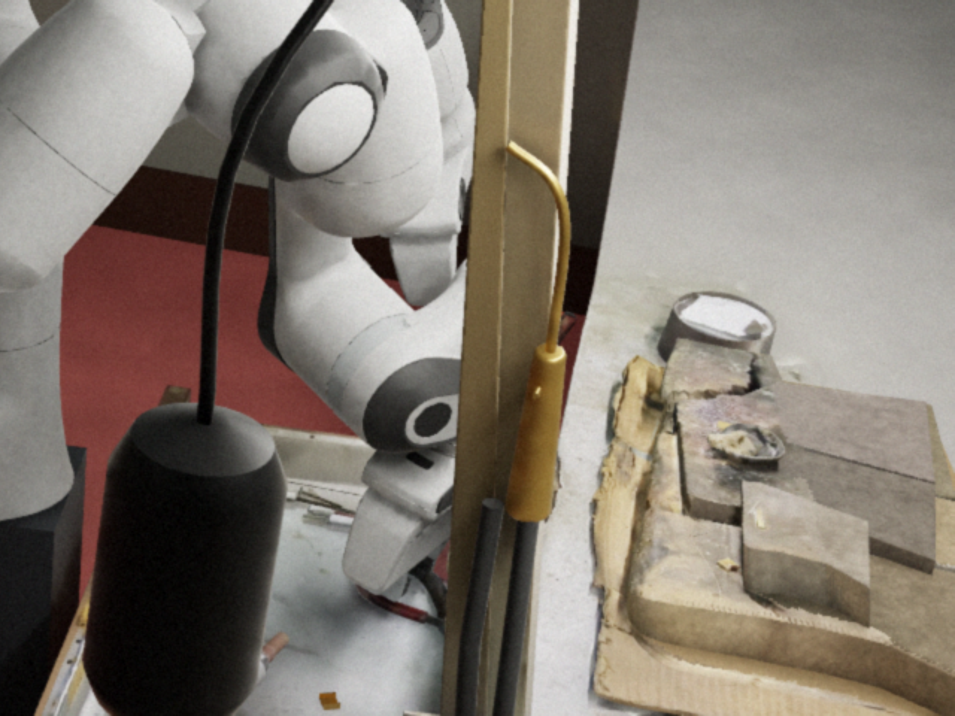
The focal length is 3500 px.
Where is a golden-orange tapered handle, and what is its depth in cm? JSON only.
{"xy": [536, 478], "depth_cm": 187.2}
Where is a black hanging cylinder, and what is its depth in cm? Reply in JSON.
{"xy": [223, 548], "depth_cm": 162.6}
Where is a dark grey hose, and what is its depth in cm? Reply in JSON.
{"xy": [479, 561], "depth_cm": 190.7}
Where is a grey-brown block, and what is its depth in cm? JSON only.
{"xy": [811, 536], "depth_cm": 237.7}
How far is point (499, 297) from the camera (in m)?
1.84
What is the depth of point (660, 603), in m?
2.35
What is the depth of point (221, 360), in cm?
465.9
